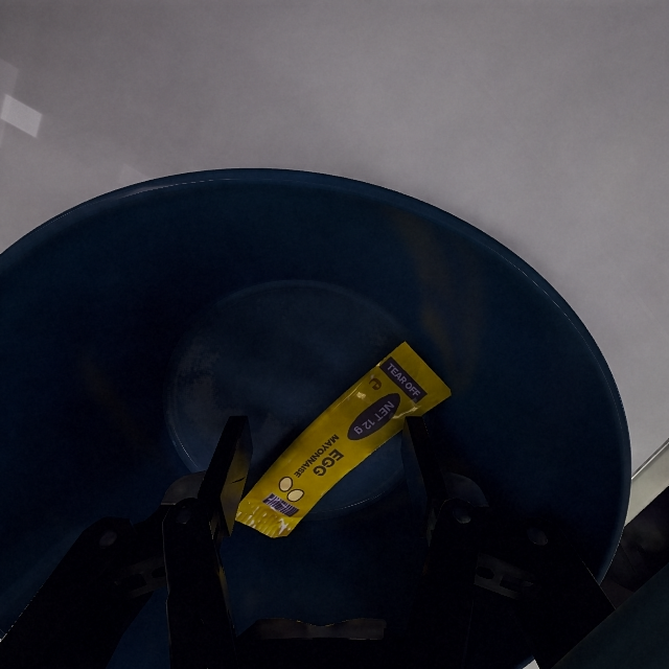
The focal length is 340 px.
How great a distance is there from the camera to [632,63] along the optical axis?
4.44 inches

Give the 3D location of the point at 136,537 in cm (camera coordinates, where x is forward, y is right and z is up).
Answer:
(9.4, -5.5, -5.6)

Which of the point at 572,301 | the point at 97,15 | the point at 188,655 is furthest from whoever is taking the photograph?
the point at 572,301

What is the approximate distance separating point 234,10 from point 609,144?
0.13 meters

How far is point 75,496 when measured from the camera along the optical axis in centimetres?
11.4

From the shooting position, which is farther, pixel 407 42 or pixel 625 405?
pixel 625 405

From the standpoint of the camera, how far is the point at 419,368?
0.435 ft

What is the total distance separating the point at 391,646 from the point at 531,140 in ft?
0.51

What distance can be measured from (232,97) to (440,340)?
0.11 m

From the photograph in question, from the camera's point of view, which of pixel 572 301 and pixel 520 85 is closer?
pixel 520 85

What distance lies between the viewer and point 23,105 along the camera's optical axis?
11.4 cm

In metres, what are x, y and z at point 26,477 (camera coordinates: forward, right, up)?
(0.101, -0.091, -0.042)

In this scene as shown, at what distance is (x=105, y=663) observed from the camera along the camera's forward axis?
0.09 metres

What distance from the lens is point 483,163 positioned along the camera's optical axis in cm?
12.2

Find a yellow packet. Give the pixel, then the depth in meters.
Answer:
(385, 409), 0.136 meters

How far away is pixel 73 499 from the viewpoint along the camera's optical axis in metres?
0.11

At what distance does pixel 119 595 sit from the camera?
0.09 metres

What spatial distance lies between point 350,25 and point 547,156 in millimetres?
80
